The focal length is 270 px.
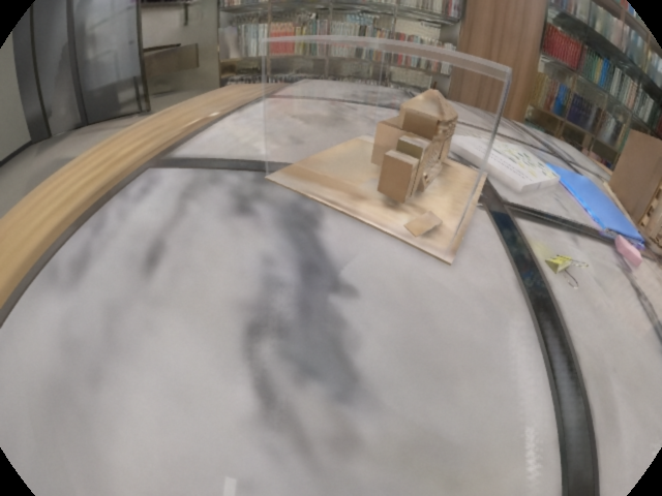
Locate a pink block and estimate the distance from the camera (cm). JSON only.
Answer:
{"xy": [620, 242], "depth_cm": 28.7}

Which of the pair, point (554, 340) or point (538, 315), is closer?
point (554, 340)

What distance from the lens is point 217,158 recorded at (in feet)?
1.286

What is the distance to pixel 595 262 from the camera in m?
0.260

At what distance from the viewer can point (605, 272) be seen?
246mm

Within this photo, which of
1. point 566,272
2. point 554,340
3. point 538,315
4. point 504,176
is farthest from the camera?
point 504,176

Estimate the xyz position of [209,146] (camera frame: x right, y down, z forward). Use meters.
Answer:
(-0.226, -0.190, 0.435)

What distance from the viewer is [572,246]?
284 mm

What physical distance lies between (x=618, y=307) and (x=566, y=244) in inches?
4.97

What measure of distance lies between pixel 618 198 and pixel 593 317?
0.741 meters

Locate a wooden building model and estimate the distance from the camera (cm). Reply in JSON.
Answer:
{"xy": [473, 207], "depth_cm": 32.1}

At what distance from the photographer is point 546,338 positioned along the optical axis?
0.176 m

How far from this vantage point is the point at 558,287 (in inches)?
8.72

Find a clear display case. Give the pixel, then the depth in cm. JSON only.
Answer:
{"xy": [384, 130], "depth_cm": 21.0}

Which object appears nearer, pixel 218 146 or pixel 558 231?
pixel 558 231

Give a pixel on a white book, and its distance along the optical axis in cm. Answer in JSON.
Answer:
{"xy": [516, 162], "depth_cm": 46.2}

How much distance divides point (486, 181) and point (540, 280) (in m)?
0.236

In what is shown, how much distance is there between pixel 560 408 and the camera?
0.125 metres

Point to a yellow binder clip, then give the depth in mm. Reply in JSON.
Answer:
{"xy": [560, 264], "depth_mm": 233}

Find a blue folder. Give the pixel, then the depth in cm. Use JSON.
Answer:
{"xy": [599, 214], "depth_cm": 37.3}

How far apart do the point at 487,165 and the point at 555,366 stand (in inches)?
15.34

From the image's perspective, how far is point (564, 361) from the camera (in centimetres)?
15.6

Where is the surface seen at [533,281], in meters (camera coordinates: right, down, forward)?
(0.218, 0.036, 0.228)
